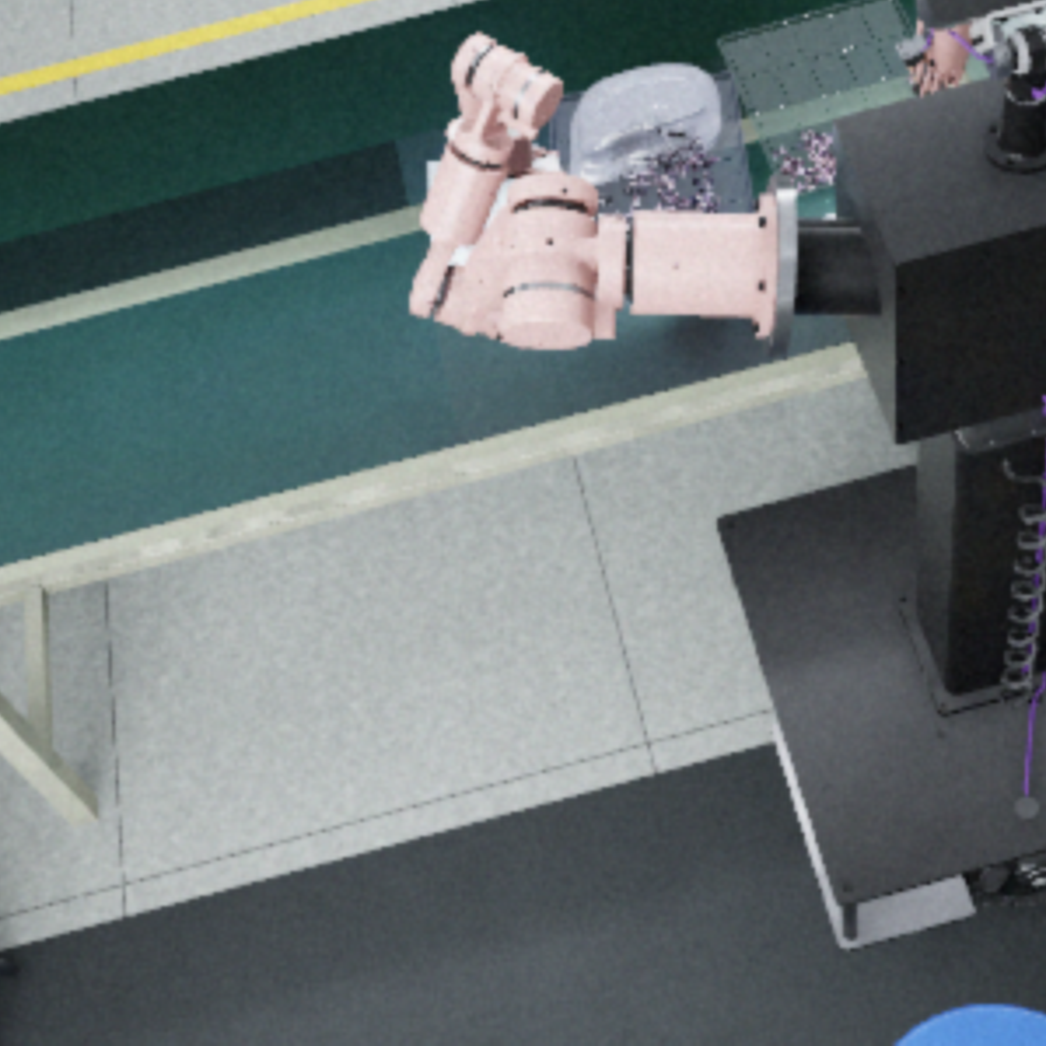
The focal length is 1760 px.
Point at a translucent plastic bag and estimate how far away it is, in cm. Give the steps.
Location: (683, 113)
Edge pixels: (570, 141), (720, 95)
Size in the image = sqrt((720 - 570)^2 + (141 - 95)^2) = 157 px
Actual size ≈ 20.1 cm
Distance from the camera = focal length * actual size / size in the image = 1760 * 20.1 / 157 = 225.3 cm
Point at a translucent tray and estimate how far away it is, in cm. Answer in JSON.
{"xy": [732, 183], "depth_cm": 222.2}
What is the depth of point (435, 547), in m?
2.866
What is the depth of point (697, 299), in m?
1.577
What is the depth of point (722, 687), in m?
2.653
